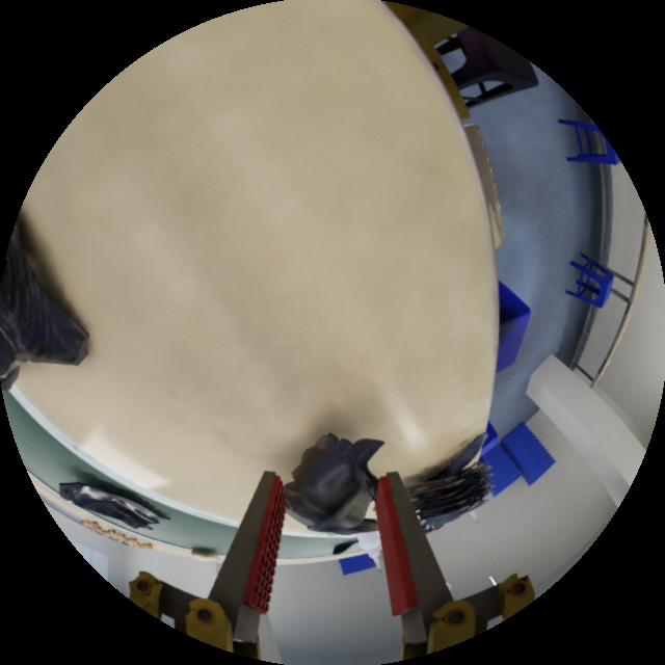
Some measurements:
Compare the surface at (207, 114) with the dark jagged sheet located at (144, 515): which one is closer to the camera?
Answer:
the surface at (207, 114)
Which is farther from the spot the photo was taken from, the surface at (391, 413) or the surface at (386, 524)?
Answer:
the surface at (391, 413)
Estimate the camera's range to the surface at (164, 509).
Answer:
roughly 6.9 inches
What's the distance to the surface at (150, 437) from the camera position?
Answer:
roughly 4.1 inches
